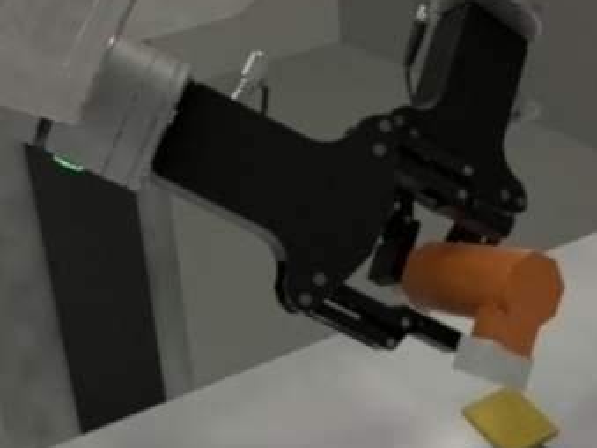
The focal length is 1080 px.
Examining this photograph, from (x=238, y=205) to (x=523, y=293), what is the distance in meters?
0.119

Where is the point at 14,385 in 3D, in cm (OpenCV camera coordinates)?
(-26.9, 15.3, 100.0)

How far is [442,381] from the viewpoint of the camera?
0.737 meters

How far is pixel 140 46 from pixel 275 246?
98mm

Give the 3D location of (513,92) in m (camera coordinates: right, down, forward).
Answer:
(0.105, -0.064, 0.545)

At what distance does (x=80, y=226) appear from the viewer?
3.006ft

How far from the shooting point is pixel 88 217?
91.8 centimetres

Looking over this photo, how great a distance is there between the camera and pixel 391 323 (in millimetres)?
451

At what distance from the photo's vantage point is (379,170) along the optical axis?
1.489 ft

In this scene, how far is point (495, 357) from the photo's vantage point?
428 millimetres

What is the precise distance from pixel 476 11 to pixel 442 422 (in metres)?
0.280

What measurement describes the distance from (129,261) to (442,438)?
37.9 cm

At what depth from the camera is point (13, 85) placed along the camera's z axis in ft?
1.110

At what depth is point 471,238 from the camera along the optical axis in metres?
0.516

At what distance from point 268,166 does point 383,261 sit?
0.272ft

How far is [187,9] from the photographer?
0.702 m

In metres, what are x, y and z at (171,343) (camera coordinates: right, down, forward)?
(-0.121, 0.114, 1.023)
